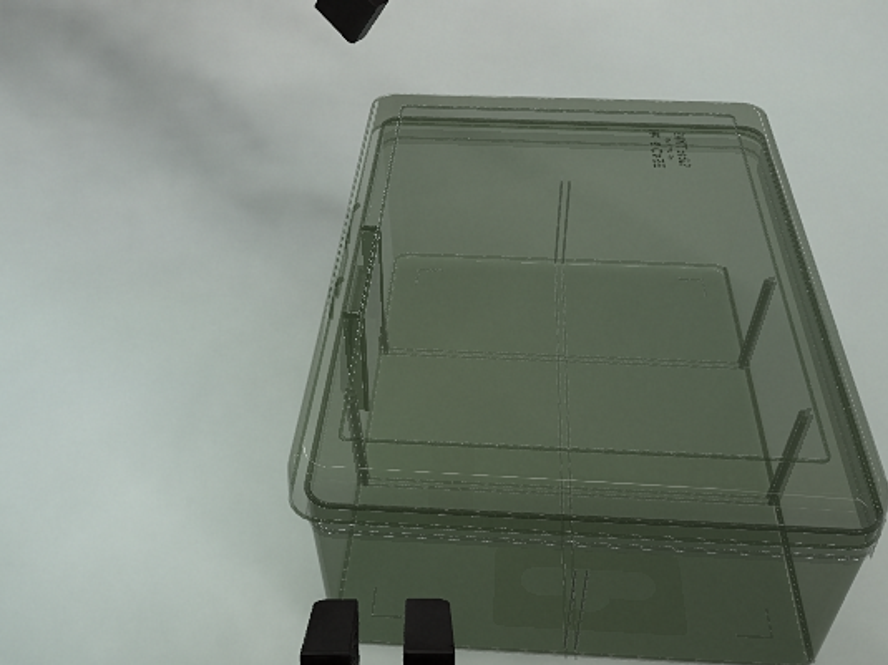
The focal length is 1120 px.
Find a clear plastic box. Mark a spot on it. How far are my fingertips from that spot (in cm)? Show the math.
Where the fingertips would meet: pixel (382, 642), depth ≈ 18.5 cm
Clear plastic box: pixel (692, 441), depth ≈ 21.9 cm
Forward = object depth - fingertip depth = 21.9 - 18.5 = 3.4 cm
Right of the fingertips ≈ 5.9 cm
Down from the fingertips ≈ -3.1 cm
Total distance = √(forward² + right² + down²) = √(3.4² + 5.9² + (-3.1)²) = 7.5 cm
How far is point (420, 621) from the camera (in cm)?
17.4
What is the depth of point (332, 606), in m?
0.18
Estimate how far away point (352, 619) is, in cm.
17.5
